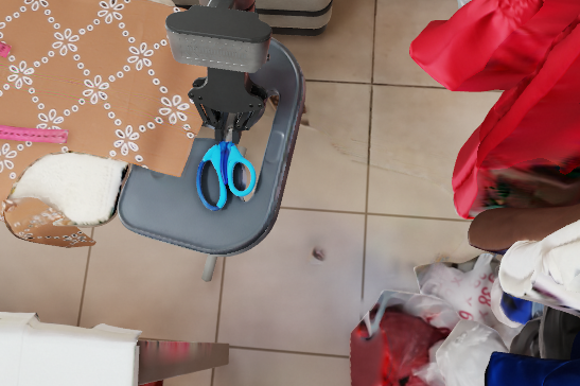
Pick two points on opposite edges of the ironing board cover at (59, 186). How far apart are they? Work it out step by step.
Actual size ≈ 13.1 cm
Edge pixels: (18, 177), (118, 199)
Size in the image = √((118 - 18)² + (199 - 177)²) = 102 px
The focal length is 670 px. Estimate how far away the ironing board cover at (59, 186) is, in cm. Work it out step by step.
Distance from the camera = focal length × actual size / size in the image = 670 × 13.1 / 102 = 86.0 cm
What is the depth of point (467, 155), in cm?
104.3
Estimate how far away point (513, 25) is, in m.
0.645
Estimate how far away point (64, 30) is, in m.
0.879
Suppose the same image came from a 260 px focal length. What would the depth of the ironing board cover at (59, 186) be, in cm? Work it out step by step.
Distance from the camera = focal length × actual size / size in the image = 260 × 13.1 / 102 = 33.4 cm
